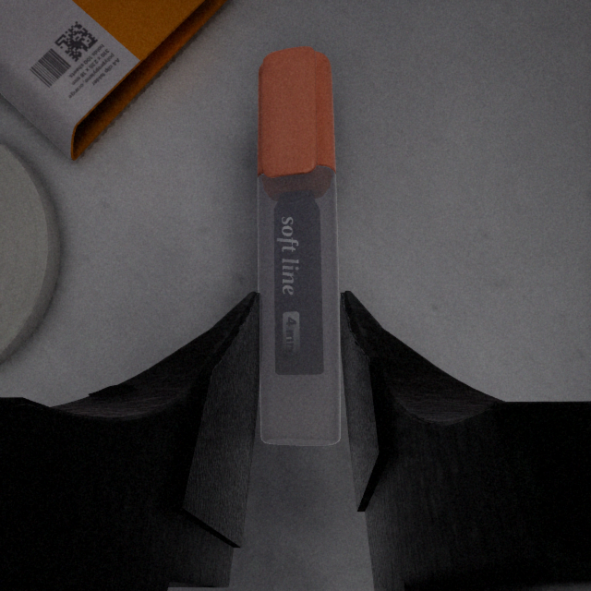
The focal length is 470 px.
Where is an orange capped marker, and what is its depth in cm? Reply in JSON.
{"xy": [286, 379], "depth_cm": 13.4}
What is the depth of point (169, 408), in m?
0.07
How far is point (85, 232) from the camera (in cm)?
19.2
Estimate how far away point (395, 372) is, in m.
0.08
